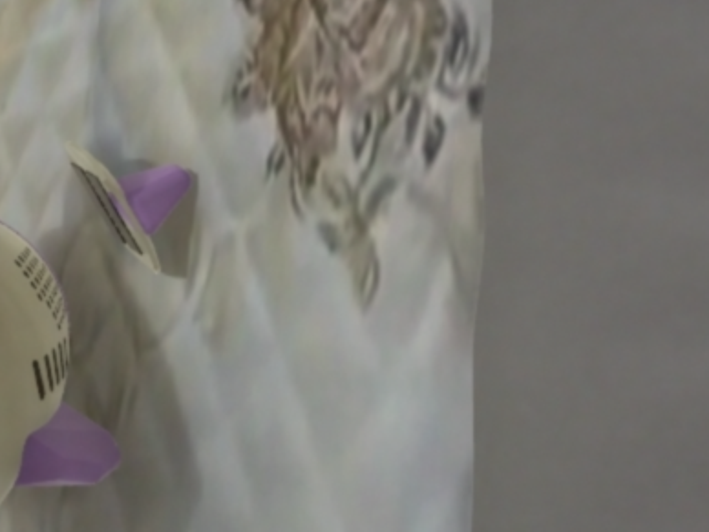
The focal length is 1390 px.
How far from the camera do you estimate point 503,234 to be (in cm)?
27.7

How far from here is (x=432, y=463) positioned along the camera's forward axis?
26.6cm

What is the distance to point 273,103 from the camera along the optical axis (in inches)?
12.88

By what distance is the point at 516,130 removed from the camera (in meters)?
0.282

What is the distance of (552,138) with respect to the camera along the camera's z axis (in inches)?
11.36

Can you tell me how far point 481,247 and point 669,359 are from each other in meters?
0.064

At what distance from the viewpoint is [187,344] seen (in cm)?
34.8

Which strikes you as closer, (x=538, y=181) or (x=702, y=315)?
(x=538, y=181)

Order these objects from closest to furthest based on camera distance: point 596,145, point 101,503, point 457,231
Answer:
1. point 457,231
2. point 596,145
3. point 101,503

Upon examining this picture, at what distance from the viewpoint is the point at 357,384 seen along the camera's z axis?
28.8 centimetres

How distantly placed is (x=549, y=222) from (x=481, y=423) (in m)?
0.044

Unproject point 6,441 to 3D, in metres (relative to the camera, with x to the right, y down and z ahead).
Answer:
(-0.083, 0.042, 0.327)

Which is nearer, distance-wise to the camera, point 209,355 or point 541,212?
point 541,212

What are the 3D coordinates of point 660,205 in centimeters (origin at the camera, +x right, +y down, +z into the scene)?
(6.6, -1.3, 30.4)

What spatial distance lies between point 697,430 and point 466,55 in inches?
4.11

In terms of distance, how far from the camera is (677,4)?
1.019ft
